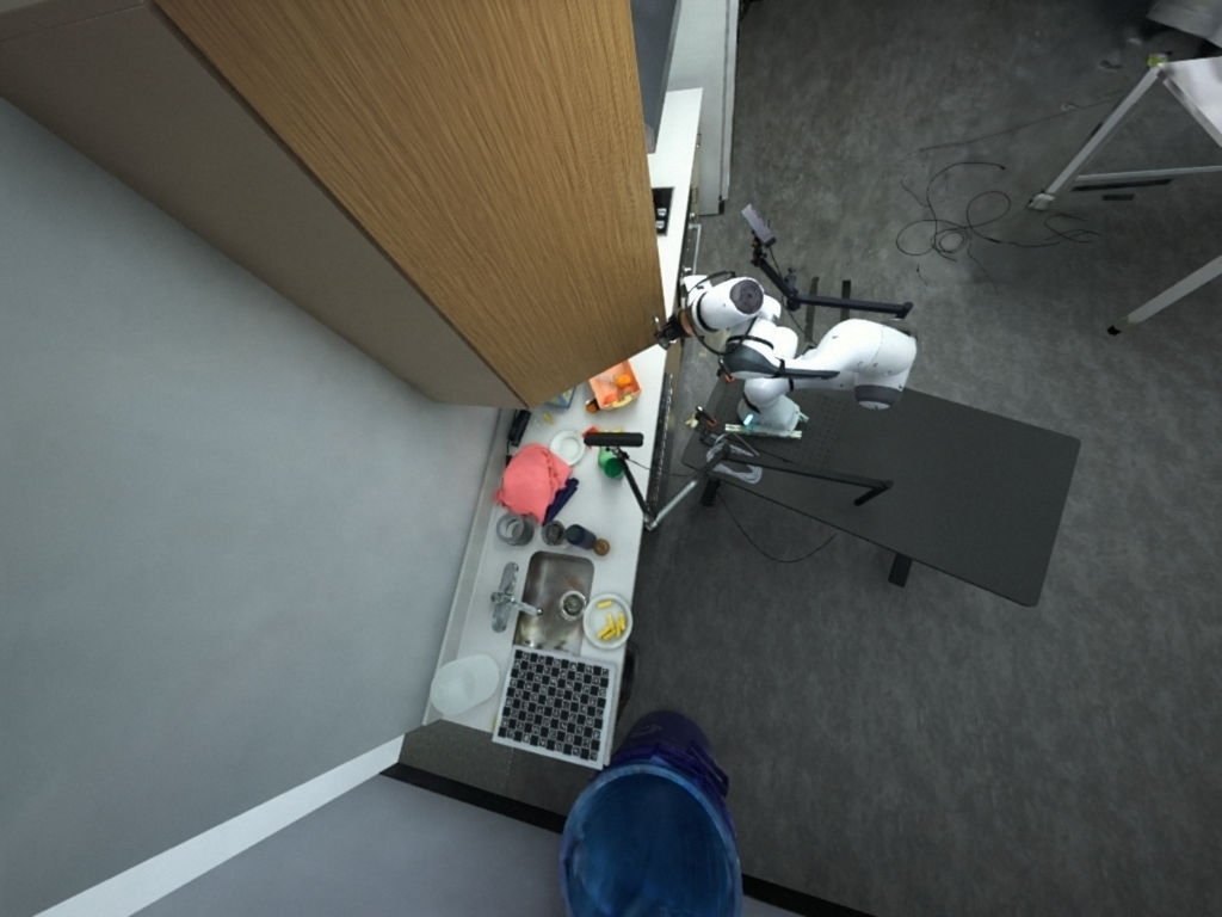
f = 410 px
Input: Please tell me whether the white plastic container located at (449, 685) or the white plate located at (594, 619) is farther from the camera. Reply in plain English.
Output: I'd go with the white plate.
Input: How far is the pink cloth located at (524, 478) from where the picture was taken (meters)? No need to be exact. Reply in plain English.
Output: 1.6 meters, roughly.
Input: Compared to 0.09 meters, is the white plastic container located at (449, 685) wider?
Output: yes
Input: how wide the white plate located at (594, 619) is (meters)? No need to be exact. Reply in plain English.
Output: About 0.2 meters across.
